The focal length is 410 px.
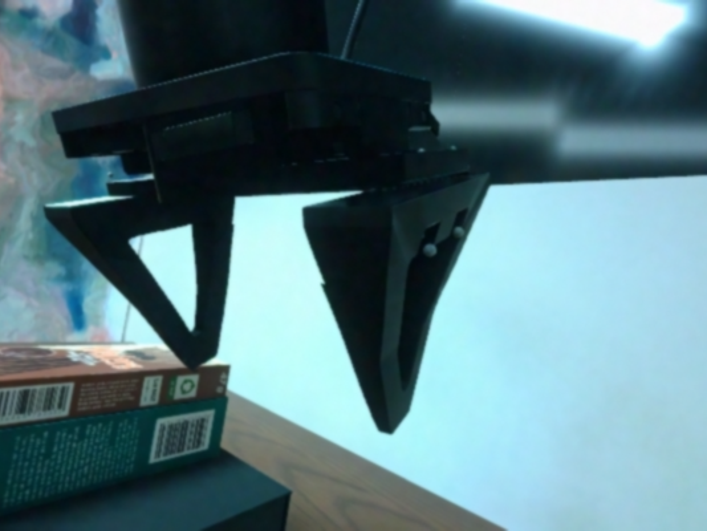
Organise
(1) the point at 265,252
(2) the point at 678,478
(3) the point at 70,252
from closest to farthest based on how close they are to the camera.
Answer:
(2) the point at 678,478, (1) the point at 265,252, (3) the point at 70,252

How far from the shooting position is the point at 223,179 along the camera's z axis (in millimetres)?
91

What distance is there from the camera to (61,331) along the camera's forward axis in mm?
1108

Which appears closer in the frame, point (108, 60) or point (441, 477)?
point (441, 477)

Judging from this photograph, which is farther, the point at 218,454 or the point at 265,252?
the point at 265,252

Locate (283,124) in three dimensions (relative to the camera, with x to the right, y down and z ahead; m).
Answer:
(-0.014, -0.029, 0.083)

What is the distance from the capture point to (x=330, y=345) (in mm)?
691

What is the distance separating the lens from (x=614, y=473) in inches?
16.22

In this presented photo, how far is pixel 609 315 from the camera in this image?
435 mm

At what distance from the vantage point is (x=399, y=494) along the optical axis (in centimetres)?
45.1

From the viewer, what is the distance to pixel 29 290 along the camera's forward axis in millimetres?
1048

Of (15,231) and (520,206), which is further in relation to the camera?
(15,231)

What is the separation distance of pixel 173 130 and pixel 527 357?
484mm

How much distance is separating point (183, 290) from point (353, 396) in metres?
0.607

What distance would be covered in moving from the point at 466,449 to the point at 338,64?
53.4 centimetres

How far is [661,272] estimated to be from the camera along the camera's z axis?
1.348ft

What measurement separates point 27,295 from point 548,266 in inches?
47.37

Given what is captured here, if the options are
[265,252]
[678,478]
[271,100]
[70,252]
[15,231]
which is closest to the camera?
[271,100]

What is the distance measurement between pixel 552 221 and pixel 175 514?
1.540 ft

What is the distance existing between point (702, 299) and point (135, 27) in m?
0.494

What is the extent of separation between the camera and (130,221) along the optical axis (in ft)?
0.481

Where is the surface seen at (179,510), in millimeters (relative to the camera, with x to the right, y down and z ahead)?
(-96, 135, 225)

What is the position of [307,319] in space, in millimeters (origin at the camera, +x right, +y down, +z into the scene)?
(-84, 98, 738)
